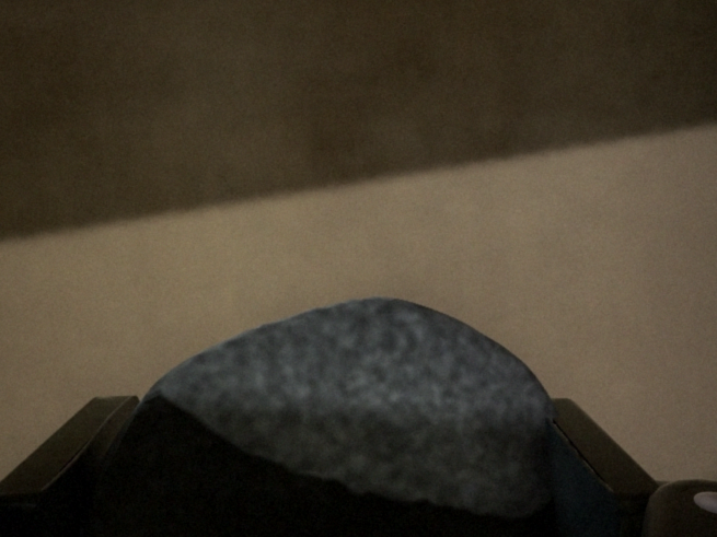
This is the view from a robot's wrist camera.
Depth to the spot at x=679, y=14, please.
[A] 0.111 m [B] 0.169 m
B
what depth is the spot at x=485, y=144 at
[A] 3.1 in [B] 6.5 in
B
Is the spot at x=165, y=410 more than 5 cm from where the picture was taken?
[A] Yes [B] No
A
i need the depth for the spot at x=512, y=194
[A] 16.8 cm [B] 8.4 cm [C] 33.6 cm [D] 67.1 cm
A
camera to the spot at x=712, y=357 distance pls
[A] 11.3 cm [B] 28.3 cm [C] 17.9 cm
C
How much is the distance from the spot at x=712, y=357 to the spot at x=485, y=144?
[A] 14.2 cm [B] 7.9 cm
B
